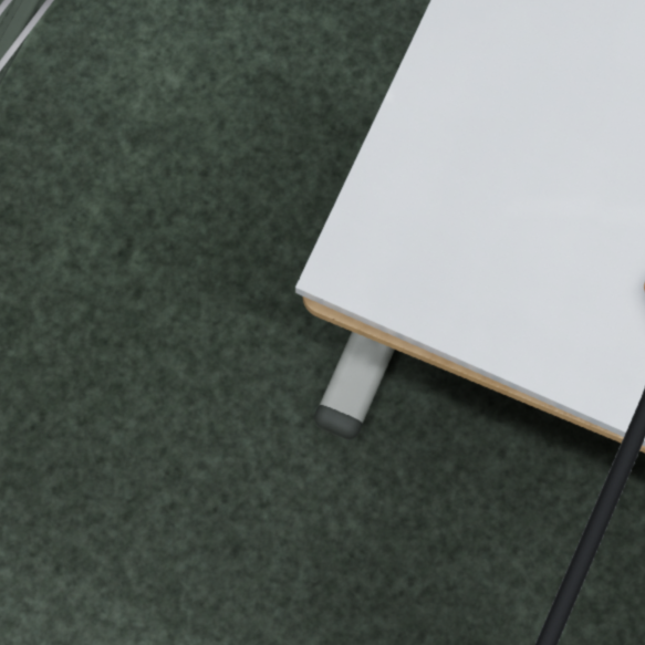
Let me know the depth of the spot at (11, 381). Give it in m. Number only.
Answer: 2.94
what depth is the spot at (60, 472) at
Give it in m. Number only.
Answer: 2.91
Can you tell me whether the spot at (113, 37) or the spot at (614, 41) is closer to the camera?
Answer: spot at (614, 41)
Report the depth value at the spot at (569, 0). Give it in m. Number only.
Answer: 2.45
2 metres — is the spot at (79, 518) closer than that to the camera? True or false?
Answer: false
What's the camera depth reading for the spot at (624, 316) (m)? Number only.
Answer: 2.35
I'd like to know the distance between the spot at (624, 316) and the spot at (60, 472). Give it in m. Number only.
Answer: 0.89
